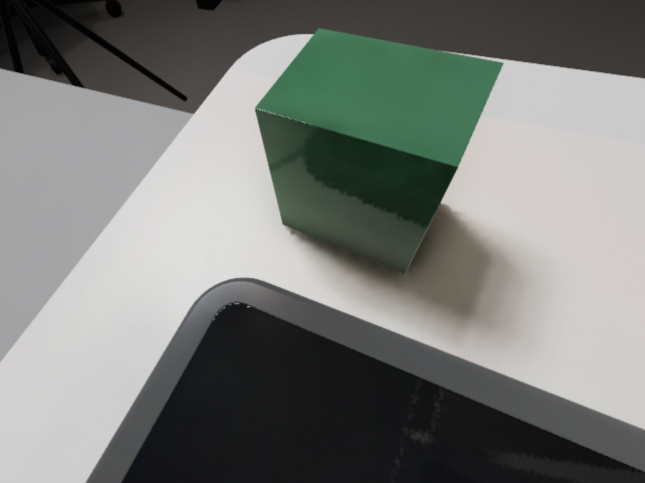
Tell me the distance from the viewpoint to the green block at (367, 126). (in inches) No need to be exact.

2 inches

